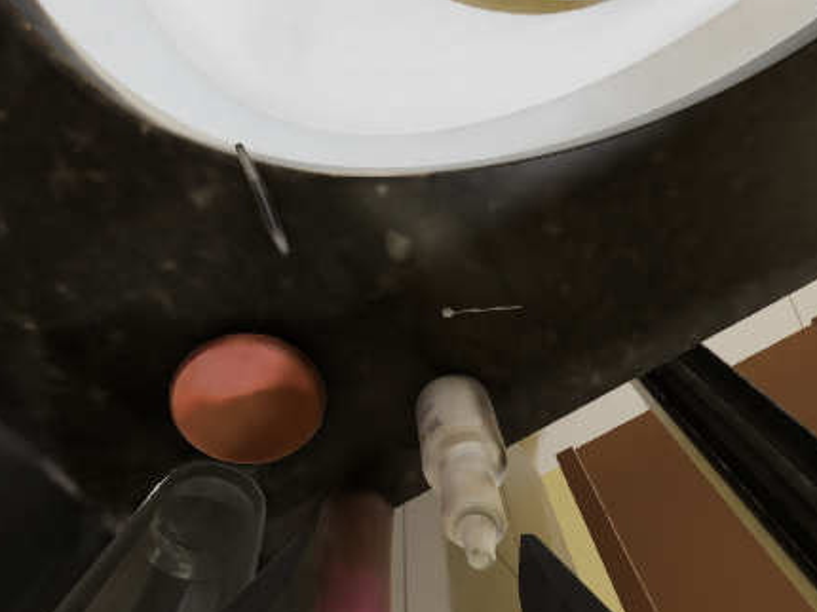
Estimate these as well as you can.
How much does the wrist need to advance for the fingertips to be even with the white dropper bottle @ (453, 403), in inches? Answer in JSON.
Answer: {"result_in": 2.7}
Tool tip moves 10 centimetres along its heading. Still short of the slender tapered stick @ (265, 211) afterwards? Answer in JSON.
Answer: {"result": false}
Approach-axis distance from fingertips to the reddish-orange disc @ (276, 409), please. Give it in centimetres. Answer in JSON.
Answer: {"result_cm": 7.4}
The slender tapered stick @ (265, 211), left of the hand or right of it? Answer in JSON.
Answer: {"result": "left"}
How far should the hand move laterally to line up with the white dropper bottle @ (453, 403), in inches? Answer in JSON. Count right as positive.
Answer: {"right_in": 0.5}
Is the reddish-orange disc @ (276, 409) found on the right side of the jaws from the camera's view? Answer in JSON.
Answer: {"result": false}
